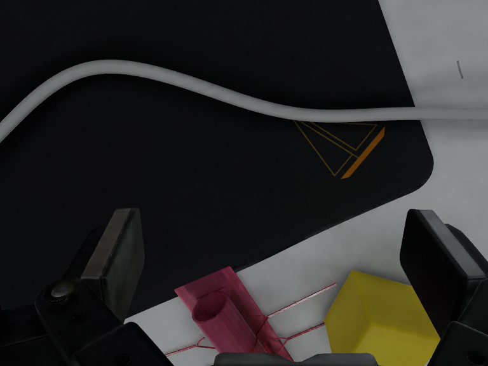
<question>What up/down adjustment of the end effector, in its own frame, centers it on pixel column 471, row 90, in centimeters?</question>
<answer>1.7 up</answer>
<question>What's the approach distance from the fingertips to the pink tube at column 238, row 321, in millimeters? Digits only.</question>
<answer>89</answer>
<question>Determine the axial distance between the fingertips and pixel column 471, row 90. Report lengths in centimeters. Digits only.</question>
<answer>10.7</answer>
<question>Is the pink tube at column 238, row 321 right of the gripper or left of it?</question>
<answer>left</answer>
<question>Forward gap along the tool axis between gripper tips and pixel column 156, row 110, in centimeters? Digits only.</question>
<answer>10.2</answer>
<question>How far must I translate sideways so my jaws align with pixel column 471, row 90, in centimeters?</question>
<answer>11.7 to the right</answer>
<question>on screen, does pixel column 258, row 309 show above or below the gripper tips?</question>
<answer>below</answer>
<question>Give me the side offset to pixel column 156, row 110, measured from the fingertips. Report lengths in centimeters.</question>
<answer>5.8 to the left</answer>
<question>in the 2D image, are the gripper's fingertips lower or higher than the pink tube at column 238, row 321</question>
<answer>higher</answer>
